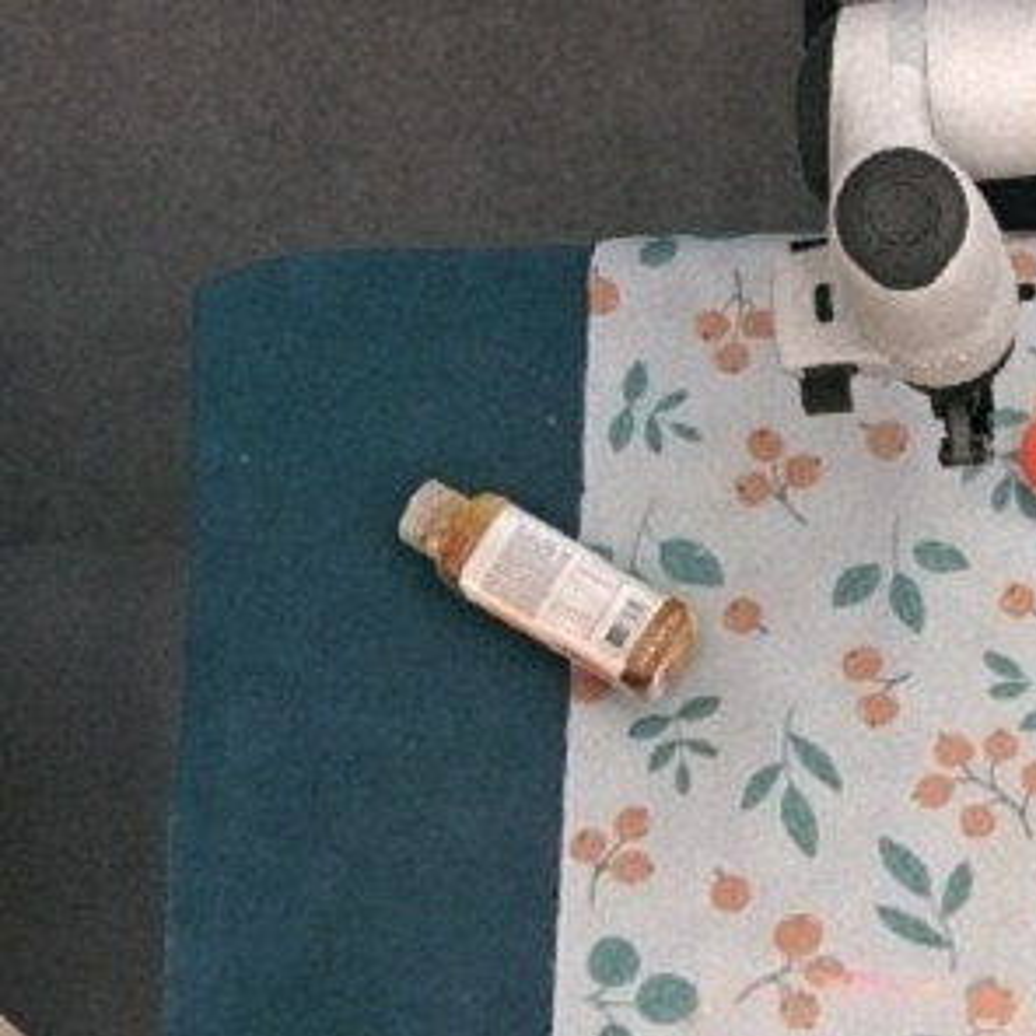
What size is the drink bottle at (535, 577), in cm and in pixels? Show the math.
Physical span: about 17.2 cm
Edges: (430, 515), (682, 664)
Span in the image = sqrt((682 - 430)^2 + (664 - 515)^2) = 293 px
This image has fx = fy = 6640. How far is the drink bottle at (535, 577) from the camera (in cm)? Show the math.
Distance = focal length * physical span / span in the image = 6640 * 17.2 / 293 = 389.8 cm
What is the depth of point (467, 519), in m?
3.919
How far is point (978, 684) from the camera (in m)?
3.943
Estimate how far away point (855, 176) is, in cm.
337.5
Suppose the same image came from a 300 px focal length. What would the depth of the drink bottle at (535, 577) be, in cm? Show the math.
Distance = focal length * physical span / span in the image = 300 * 17.2 / 293 = 17.6 cm
